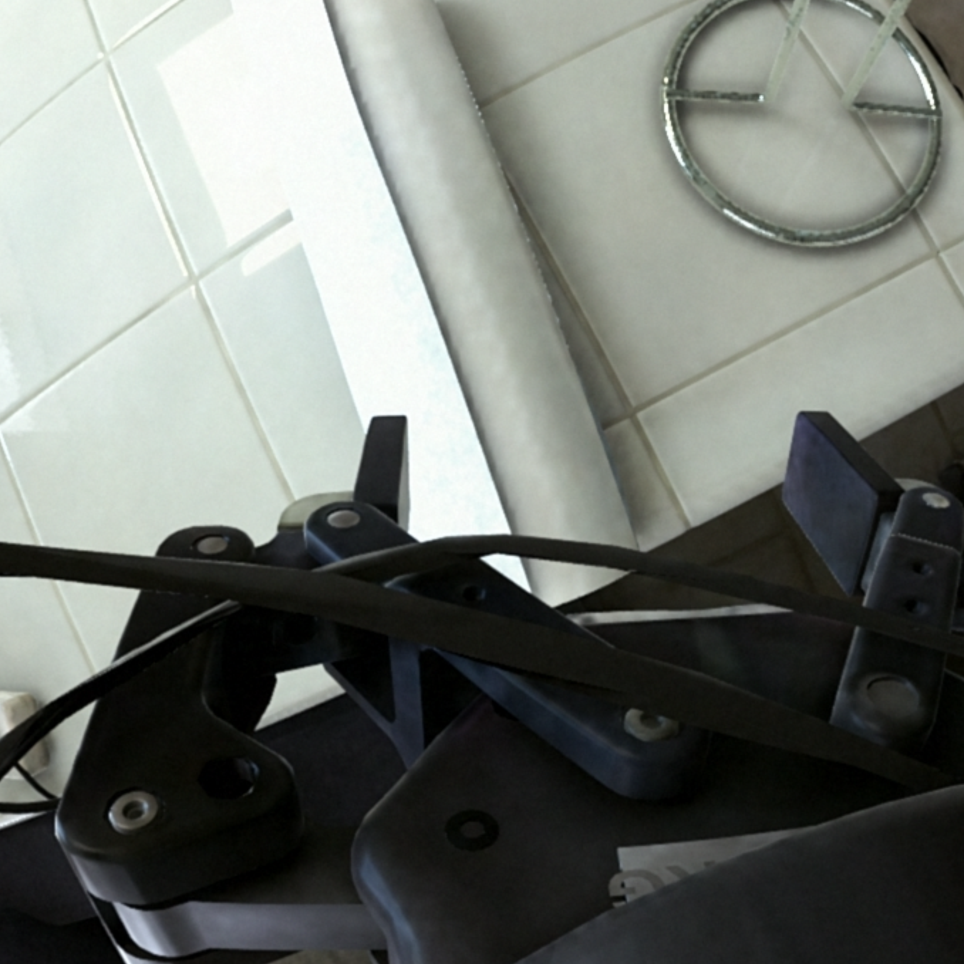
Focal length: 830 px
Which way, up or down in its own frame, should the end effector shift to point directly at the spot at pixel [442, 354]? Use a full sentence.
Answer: To aim directly at the spot at pixel [442, 354], the end effector must shift, in its own frame, down.
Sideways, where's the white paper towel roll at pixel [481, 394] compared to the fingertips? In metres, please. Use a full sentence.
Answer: The horizontal offset in the image from the tool tip to the white paper towel roll at pixel [481, 394] is 0.021 m to the left.
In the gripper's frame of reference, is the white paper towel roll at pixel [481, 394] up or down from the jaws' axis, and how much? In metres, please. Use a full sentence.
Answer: The up/down move of the end effector in its own frame that lines it up with the white paper towel roll at pixel [481, 394] is 0.031 m down.
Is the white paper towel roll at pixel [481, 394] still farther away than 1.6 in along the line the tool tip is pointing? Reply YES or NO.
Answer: YES
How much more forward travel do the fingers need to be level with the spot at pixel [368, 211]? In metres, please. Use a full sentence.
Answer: Along where the gripper points, the separation between its tips and the spot at pixel [368, 211] is 0.131 m.
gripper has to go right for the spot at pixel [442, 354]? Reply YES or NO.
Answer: NO
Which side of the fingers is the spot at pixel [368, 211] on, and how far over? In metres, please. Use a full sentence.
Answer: Lining my fingers up with the spot at pixel [368, 211] takes a sideways move of 0.058 m to the left.
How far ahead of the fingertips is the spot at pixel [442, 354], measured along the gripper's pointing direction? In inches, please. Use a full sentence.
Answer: Measured along the approach axis, the fingertips are short of the spot at pixel [442, 354] by 4.1 in.
